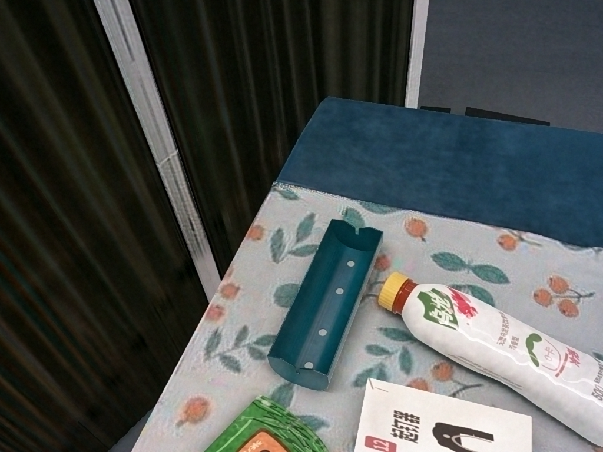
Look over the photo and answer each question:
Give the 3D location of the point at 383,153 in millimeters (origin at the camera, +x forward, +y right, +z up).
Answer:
(689, 107, 95)

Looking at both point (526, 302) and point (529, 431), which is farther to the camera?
point (526, 302)

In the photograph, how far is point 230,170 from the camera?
3.197 ft

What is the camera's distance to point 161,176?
0.90m

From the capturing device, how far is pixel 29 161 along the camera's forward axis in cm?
70.4

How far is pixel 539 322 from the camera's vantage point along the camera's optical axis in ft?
1.68

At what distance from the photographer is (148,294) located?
1.03 meters

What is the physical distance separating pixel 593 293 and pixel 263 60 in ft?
1.89

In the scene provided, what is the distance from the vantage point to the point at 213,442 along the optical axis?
444 mm

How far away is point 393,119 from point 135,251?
20.08 inches

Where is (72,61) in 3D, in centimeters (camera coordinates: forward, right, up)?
(68.5, -29.6, 21.3)

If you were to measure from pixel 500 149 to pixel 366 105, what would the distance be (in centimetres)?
19.5

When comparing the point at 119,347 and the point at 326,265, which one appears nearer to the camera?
the point at 326,265

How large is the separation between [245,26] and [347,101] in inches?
7.58

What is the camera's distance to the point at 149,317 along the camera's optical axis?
1.06 meters

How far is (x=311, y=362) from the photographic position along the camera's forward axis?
505 millimetres

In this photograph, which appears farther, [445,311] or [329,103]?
[329,103]
